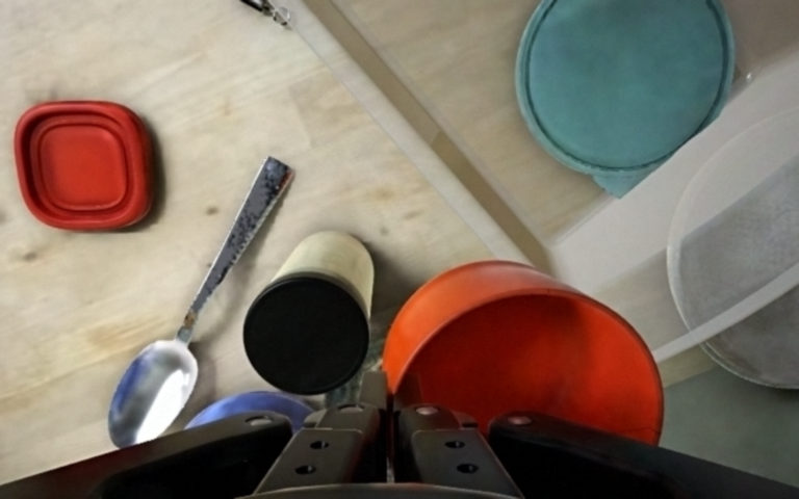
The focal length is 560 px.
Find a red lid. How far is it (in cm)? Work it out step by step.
Location: (113, 161)
Endpoints: (15, 165), (152, 165)
Span in pixels = 152 − 15 = 137 px
Real span ≈ 6.8 cm
Depth = focal length × real span ÷ span in pixels = 560 × 6.8 ÷ 137 = 27.8 cm
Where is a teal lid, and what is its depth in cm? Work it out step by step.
Location: (659, 86)
Endpoints: (518, 99), (725, 99)
Span in pixels = 725 − 518 = 207 px
Real span ≈ 10.8 cm
Depth = focal length × real span ÷ span in pixels = 560 × 10.8 ÷ 207 = 29.2 cm
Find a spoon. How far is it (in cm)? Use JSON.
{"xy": [157, 367], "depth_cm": 32.7}
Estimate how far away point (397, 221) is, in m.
0.314
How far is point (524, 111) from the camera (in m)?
0.291
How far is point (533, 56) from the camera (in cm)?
28.6
